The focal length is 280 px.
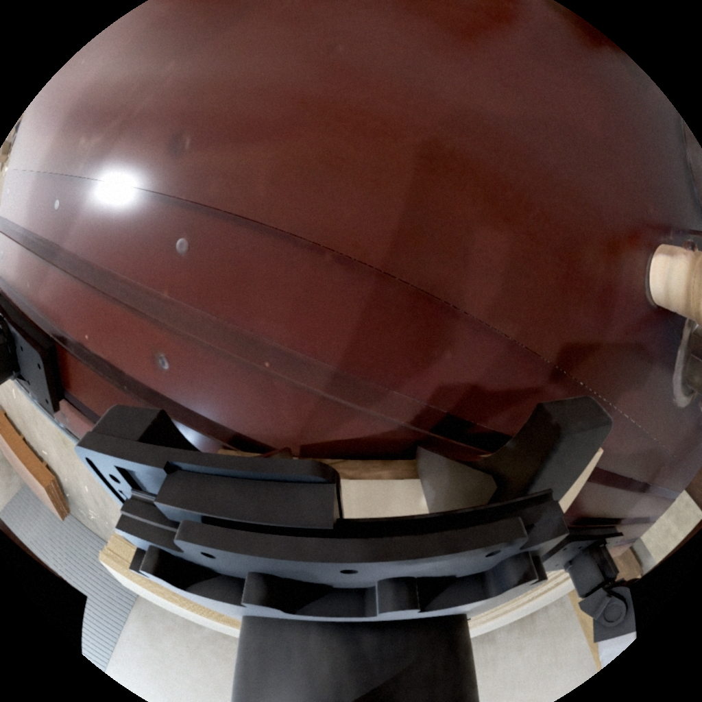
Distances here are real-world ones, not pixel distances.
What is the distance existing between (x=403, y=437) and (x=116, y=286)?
0.20 metres

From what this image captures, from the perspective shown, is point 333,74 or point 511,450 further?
point 333,74

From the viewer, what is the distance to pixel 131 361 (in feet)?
0.48

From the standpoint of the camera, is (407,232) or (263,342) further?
(263,342)

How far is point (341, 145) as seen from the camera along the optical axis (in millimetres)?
99

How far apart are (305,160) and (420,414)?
0.463ft

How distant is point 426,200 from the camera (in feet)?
0.35

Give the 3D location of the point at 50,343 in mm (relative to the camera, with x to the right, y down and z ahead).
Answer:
(-265, -6, 143)

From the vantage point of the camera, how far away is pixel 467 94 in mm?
84

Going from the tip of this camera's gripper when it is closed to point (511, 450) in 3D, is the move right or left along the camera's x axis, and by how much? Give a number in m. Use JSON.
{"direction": "right", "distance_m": 0.039}

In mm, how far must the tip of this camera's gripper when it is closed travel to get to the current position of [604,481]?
268

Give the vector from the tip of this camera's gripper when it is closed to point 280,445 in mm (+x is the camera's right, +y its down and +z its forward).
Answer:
(-45, -1, 6)

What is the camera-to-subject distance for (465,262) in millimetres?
117

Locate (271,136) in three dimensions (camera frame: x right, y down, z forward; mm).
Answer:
(-36, -98, 98)

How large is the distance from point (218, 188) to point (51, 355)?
219 millimetres

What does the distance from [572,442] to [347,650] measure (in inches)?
2.31

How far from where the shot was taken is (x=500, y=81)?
78mm

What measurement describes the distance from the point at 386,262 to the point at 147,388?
6.75 inches

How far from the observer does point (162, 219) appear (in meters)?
0.11

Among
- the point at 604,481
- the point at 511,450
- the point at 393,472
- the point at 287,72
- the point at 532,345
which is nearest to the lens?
the point at 511,450

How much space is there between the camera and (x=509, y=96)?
81mm

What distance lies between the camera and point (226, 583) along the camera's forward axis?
0.03 metres

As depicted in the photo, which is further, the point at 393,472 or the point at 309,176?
the point at 393,472

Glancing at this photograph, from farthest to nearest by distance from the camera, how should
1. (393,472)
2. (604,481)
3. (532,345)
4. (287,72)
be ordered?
(604,481)
(393,472)
(532,345)
(287,72)

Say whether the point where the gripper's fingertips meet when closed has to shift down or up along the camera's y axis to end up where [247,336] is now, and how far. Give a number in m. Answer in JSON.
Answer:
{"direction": "up", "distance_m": 0.068}

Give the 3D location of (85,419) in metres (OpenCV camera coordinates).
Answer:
(-0.253, 0.065, 0.175)

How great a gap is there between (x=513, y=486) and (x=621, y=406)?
7.53 inches
